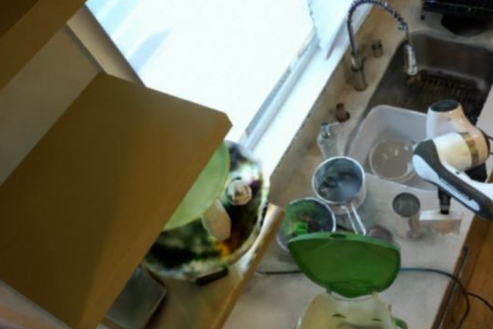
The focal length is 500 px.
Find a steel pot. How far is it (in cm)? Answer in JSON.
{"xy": [341, 184], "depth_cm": 172.2}
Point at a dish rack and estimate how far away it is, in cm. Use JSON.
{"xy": [467, 6], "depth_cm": 193.0}
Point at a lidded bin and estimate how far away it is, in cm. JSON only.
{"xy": [334, 270], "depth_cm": 126.8}
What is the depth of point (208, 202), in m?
0.883
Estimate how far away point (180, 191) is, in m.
0.801
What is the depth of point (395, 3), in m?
2.172
